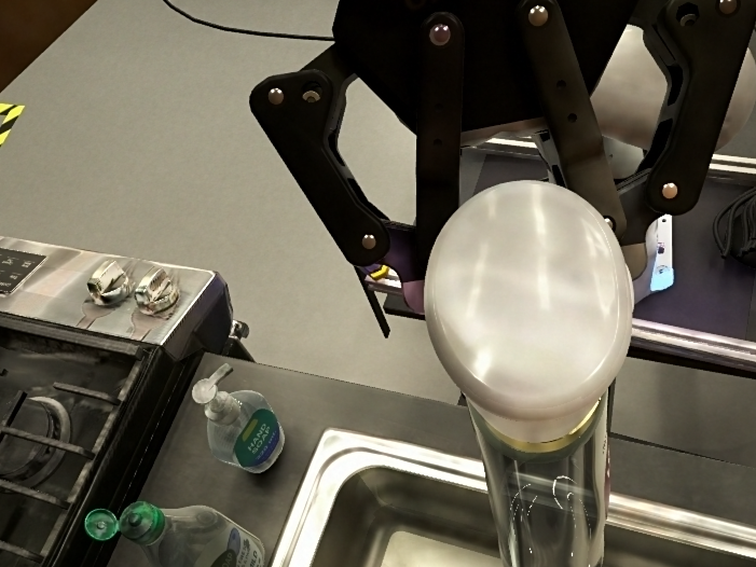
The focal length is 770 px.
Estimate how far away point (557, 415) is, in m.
0.172
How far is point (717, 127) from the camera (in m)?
0.200
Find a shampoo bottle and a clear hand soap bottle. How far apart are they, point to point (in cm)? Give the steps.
Shampoo bottle: at (495, 308), depth: about 18.1 cm
Clear hand soap bottle: at (252, 425), depth: about 80.1 cm
Difference across the image: about 18.3 cm
Depth difference = 80.1 - 18.1 = 62.0 cm
Distance = sqrt(difference across the image^2 + depth difference^2) = sqrt(18.3^2 + 62.0^2) = 64.6 cm
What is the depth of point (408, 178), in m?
2.162
